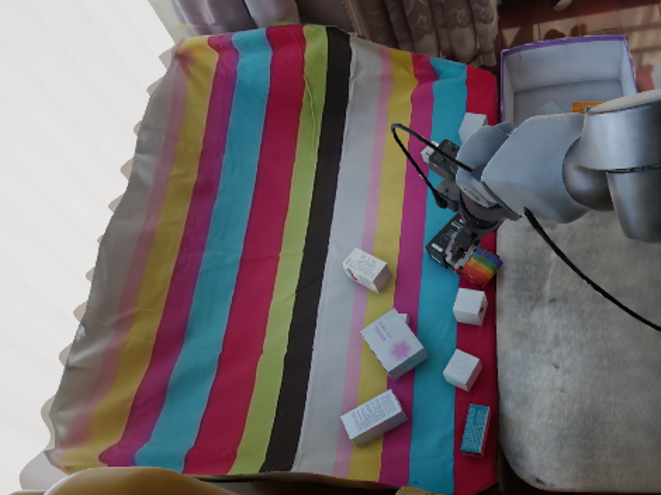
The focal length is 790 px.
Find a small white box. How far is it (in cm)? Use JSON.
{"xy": [457, 367], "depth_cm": 117.6}
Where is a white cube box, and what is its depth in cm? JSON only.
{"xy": [474, 305], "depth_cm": 121.8}
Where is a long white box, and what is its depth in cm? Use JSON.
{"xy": [376, 414], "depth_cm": 116.0}
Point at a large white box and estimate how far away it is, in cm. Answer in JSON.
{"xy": [398, 360], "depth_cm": 118.7}
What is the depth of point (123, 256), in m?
1.30
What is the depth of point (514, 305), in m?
1.21
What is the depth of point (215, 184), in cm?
145.4
